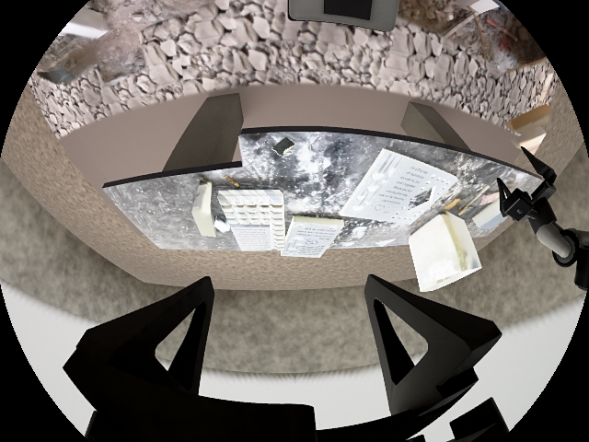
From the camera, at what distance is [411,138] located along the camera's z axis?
0.385 m

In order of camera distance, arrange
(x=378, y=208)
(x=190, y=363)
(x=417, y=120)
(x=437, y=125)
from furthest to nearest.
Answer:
1. (x=417, y=120)
2. (x=437, y=125)
3. (x=378, y=208)
4. (x=190, y=363)

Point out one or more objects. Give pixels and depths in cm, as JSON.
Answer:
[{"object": "large rectangular board", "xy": [398, 180], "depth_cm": 46.3}, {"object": "large white open container", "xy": [440, 259], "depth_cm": 56.8}, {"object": "white plaque", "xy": [306, 229], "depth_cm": 62.9}]

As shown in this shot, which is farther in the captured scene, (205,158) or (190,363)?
(205,158)

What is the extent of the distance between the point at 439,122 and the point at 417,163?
0.887 m

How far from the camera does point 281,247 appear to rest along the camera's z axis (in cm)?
71.9

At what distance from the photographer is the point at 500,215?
55.6 centimetres

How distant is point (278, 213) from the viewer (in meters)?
0.544

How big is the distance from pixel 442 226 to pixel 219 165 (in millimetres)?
701

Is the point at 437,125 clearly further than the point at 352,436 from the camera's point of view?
Yes

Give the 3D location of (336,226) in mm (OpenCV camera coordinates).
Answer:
(127, 18, 622)

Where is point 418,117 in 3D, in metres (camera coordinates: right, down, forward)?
(0.744, -0.622, 0.984)

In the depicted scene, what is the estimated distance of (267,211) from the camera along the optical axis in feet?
1.745

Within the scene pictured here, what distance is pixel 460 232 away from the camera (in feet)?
1.815

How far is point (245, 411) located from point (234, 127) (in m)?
1.121

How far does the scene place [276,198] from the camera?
49.5 cm

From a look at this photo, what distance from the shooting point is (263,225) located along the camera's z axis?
1.957 ft

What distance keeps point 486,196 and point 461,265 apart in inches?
11.34
